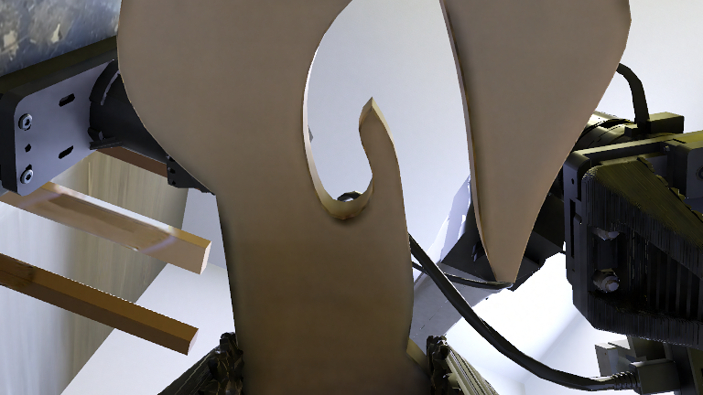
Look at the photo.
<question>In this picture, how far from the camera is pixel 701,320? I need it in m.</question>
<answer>about 0.157 meters</answer>
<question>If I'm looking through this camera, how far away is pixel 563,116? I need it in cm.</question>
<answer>about 6.6 centimeters</answer>
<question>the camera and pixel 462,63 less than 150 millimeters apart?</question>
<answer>yes</answer>
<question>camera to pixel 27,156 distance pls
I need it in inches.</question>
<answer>about 12.0 inches</answer>
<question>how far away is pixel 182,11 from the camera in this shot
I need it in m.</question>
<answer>about 0.062 meters</answer>
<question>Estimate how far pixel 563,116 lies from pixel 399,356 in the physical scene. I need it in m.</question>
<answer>about 0.047 meters</answer>
